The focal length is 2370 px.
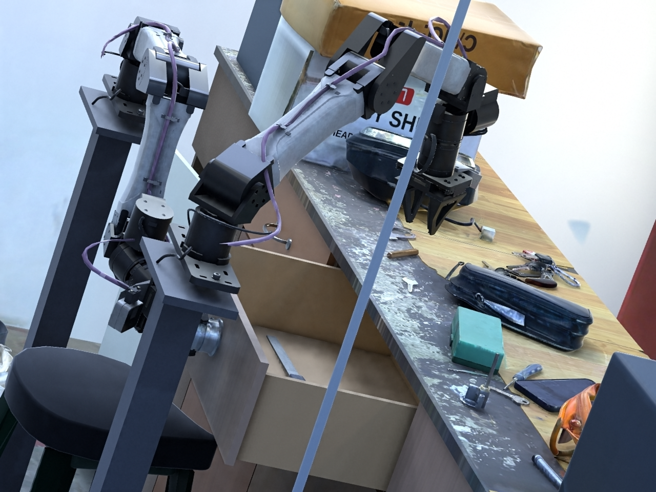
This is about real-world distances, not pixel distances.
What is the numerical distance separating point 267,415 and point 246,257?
19.75 inches

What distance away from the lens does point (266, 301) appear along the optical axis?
3.624 metres

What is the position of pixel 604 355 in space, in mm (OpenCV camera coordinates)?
(409, 163, 3510)

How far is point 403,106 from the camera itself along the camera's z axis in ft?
12.999

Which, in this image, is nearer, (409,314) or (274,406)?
(274,406)

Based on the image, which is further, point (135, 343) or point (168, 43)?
point (135, 343)

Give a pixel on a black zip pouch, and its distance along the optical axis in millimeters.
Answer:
(565, 326), 3466 millimeters

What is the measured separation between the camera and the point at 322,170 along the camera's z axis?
12.958ft

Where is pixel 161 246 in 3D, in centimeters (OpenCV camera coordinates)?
(-22.9, 0.0, 326.0)

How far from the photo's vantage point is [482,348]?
3.252 meters

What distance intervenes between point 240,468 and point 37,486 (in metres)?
0.423

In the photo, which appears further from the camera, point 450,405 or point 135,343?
point 135,343

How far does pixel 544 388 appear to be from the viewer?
325.1 centimetres

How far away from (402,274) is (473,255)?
0.798 feet

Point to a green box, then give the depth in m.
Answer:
(484, 333), 3.311 m

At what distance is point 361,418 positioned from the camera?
3.167 meters

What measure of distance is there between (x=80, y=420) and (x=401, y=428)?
55.2 cm

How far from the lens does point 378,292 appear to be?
3.442 m

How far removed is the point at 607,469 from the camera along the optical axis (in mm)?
2756
